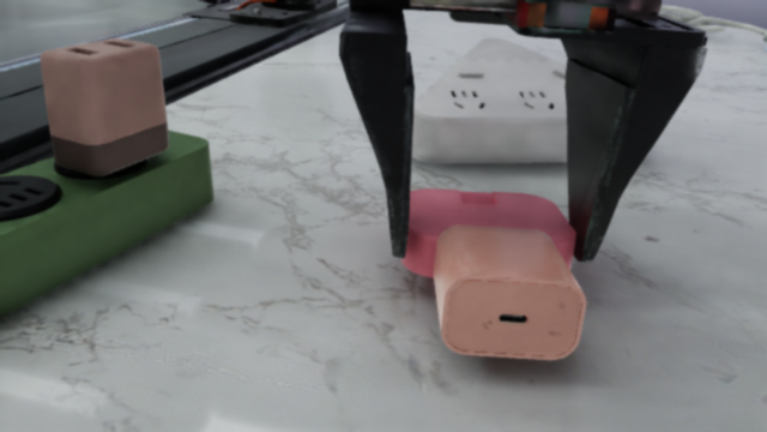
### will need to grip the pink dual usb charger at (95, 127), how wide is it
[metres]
approx. 0.044 m

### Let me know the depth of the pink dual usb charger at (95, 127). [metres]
approx. 0.244 m

